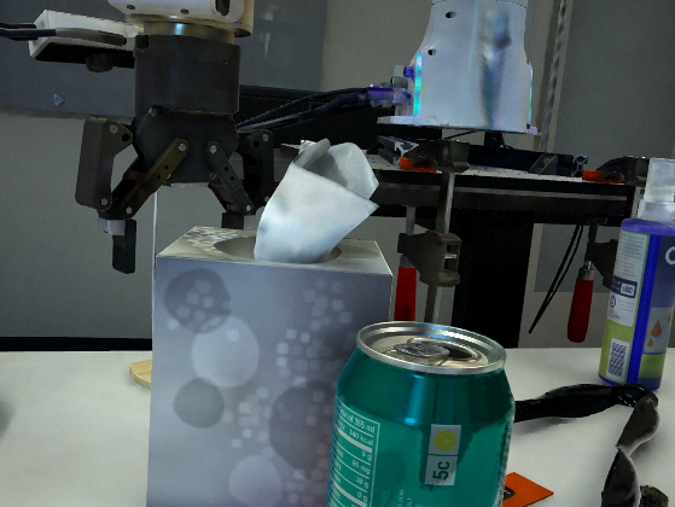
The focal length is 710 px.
Could you estimate how much farther the purple spray bottle at column 650, row 266 is from the camera than the grey tissue box at column 249, row 377 (cm)? Roughly is fine. Say it as you would aloud. twenty-three centimetres
What distance is the green soda can at column 423, row 386 from the camera at (cm)? Roughly is fine. Say it as you would aloud. twenty-three centimetres
is the camera less than 100 centimetres away from point column 574, row 208
Return a boolean. true
How far is point column 365, row 360 from me, looking through this camera (cm)? Roughly is fine. Say it as you would aloud. twenty-five centimetres
Depth of point column 199, row 433 from the viewer (cm)? Roughly is fine. Say it as you would aloud. thirty-five centimetres
Next, the distance between the green soda can at column 423, row 386 and the grey tissue box at column 249, row 377. I need it in cm. Roughly is fine. Say it as you would aloud. thirteen centimetres
Please determine how far apart point column 318, row 475 and the purple spray bottle at column 650, row 266 are. I need it in cm. Roughly is fine. Say it as you would aloud. thirty-six centimetres
